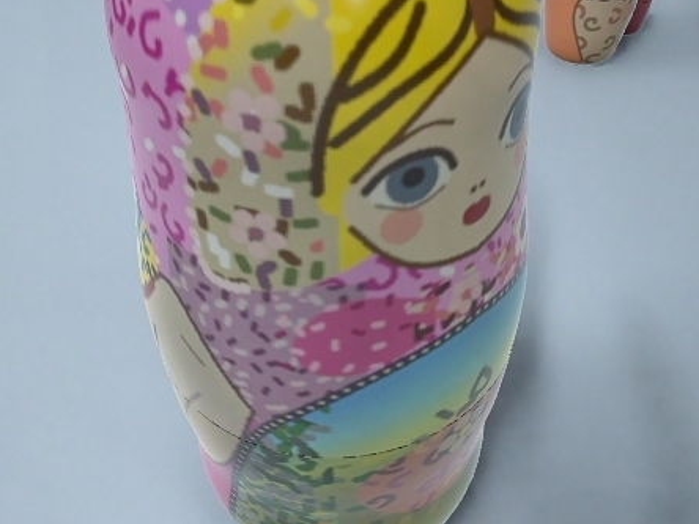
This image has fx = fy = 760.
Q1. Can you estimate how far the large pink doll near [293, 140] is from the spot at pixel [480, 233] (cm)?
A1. 3.7

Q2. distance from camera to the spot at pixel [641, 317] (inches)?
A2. 9.8

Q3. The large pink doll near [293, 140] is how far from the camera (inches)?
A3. 3.7

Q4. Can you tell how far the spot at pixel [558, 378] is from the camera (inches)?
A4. 9.2

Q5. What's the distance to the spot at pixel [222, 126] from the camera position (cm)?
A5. 9.6

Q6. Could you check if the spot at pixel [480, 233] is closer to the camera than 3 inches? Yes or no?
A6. no

